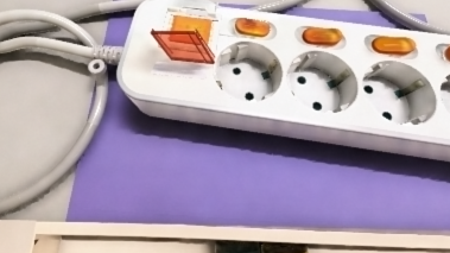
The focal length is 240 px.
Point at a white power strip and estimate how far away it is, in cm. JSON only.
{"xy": [350, 82], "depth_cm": 14.1}
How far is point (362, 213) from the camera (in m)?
0.15
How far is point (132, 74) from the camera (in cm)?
13.7
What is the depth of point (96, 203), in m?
0.15
